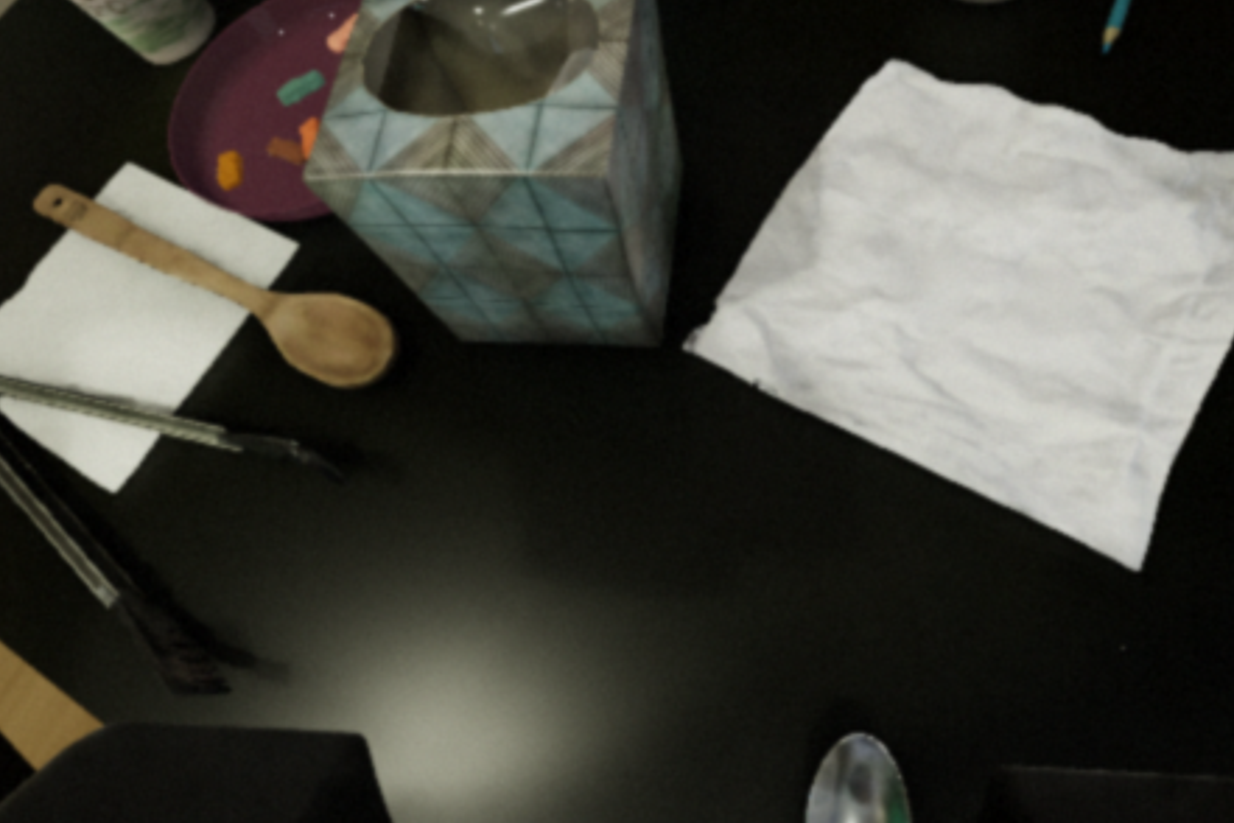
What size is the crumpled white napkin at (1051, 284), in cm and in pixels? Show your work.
Real size: about 20.3 cm
Edges: (804, 165), (1219, 365)
Apparent size = sqrt((1219 - 804)^2 + (365 - 165)^2) = 461 px
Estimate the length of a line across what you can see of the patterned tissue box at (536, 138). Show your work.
Real size: about 15.8 cm
Edges: (316, 138), (677, 138)
Apparent size = 677 - 316 = 361 px
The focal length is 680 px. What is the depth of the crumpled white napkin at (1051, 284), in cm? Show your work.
Distance = focal length * real size / apparent size = 680 * 20.3 / 461 = 29.9 cm
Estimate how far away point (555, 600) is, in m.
0.301
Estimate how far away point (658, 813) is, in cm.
26.4
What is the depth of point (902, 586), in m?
0.278
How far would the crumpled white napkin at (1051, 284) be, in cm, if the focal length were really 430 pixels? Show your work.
Distance = focal length * real size / apparent size = 430 * 20.3 / 461 = 18.9 cm
